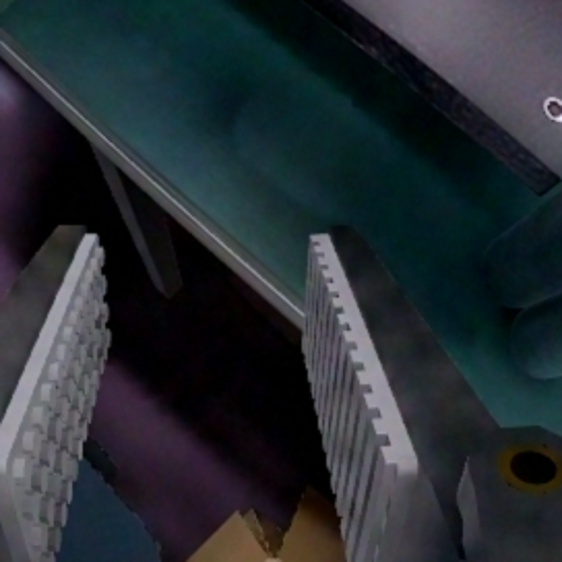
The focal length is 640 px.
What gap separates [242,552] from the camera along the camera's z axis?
1.972ft

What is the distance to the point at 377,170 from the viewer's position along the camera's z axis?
19.8 cm

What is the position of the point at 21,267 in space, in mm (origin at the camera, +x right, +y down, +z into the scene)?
(-387, -11, 912)

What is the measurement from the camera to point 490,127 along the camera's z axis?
165 millimetres

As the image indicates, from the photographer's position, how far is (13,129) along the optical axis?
95.5 centimetres

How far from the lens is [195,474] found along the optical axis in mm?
879

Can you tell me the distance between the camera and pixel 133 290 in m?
0.924

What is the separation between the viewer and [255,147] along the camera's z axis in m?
0.196

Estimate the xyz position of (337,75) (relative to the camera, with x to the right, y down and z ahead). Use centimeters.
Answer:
(2.0, -6.7, 20.4)

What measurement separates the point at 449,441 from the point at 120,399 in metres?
0.879

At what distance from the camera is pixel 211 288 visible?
93.6 cm

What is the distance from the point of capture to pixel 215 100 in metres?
0.198

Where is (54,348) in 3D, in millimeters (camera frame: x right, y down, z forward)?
(-26, 9, 73)
